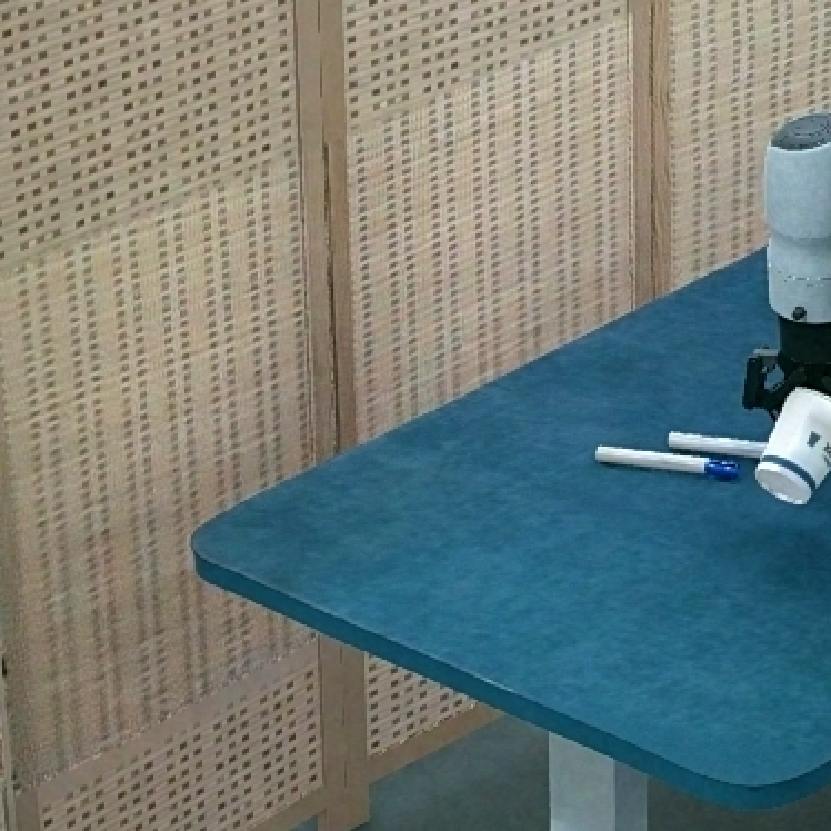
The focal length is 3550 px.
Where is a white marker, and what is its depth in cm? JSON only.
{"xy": [638, 456], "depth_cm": 339.7}
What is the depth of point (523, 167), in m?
4.049
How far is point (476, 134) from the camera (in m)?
3.978
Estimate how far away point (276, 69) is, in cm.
372.2
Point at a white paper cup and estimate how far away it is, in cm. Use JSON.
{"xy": [792, 456], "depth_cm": 319.4}
